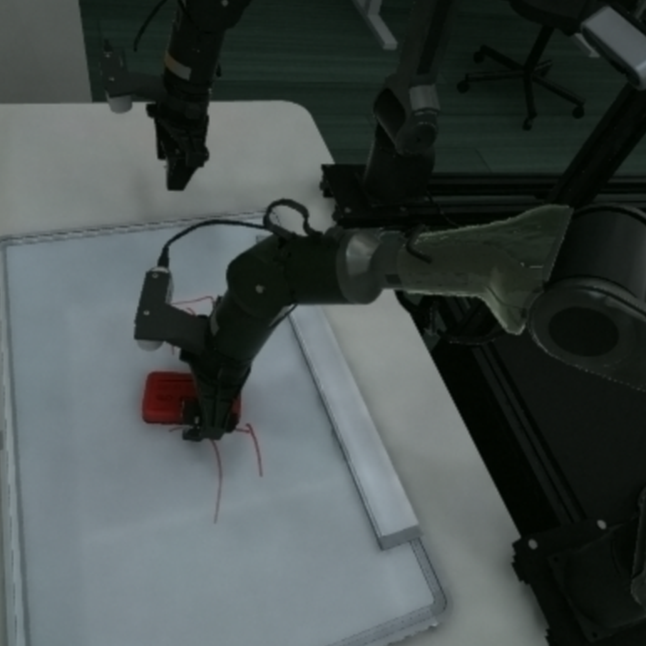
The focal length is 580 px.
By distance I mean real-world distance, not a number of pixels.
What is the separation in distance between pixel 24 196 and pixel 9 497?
45.4cm

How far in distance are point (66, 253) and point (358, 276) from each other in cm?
50.6

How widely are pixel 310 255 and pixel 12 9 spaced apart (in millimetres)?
1006

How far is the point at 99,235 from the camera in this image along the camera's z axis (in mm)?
791

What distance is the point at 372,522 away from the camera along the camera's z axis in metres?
0.612

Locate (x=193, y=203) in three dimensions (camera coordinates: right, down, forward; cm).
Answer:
(-19.8, -18.3, 87.9)

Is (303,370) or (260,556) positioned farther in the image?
(303,370)

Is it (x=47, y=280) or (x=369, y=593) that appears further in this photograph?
(x=47, y=280)

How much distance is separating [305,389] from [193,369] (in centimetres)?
17.4

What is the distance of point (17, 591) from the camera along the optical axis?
520 millimetres

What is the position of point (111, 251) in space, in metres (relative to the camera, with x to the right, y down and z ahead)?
(-0.285, -0.097, 0.778)

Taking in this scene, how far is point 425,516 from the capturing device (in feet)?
2.114

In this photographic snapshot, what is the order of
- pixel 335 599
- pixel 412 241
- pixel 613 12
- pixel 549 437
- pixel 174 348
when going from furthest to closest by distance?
1. pixel 549 437
2. pixel 174 348
3. pixel 335 599
4. pixel 613 12
5. pixel 412 241

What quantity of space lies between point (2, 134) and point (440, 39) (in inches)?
26.58

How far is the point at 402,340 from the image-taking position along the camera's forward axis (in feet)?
2.593

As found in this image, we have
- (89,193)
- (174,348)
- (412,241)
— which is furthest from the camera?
(89,193)

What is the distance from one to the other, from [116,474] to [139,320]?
0.576 ft

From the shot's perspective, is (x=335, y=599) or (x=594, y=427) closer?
(x=335, y=599)

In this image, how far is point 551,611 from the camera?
0.574 m

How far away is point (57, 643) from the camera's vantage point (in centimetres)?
50.4

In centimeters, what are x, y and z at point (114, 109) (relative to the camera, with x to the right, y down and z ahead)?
(-23.5, -24.1, 64.7)

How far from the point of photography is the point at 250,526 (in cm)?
59.3

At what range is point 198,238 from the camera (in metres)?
0.822
